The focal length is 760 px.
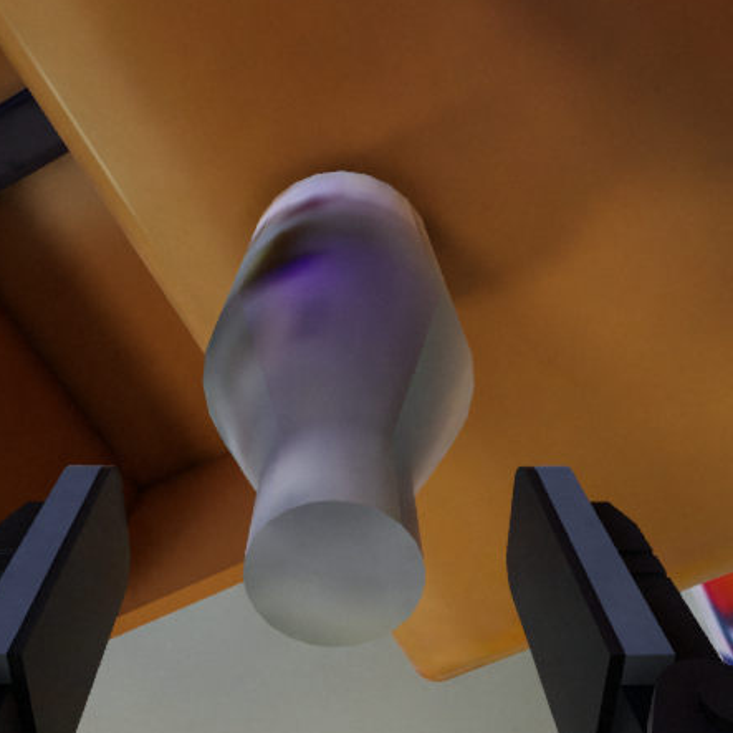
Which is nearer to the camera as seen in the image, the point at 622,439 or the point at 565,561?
the point at 565,561

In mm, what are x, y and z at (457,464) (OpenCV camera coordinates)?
(32, 35, 278)

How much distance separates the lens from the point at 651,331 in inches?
10.13

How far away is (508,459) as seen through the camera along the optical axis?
10.92 inches

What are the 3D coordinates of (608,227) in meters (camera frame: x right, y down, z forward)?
(0.076, -0.044, 0.241)

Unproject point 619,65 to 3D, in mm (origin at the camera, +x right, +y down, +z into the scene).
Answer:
(74, -88, 220)

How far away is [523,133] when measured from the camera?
228 mm

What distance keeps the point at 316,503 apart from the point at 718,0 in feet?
0.64

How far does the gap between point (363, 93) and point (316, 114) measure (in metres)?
0.01

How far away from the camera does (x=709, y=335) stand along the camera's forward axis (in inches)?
10.17

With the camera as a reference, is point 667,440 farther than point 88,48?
Yes

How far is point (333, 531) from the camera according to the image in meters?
0.10

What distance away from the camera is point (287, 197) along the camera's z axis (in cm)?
21.1

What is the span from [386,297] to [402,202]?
0.268 feet

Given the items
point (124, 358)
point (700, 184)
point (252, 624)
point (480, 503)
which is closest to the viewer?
point (700, 184)

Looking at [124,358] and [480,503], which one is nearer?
[480,503]

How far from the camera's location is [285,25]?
212mm

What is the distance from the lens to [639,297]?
25.2cm

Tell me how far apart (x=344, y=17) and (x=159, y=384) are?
0.31m

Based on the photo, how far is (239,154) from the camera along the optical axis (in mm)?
228

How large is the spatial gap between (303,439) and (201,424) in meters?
0.38

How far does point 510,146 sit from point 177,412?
1.024 ft

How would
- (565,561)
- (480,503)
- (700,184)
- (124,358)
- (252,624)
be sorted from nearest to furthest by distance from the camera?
(565,561), (700,184), (480,503), (124,358), (252,624)
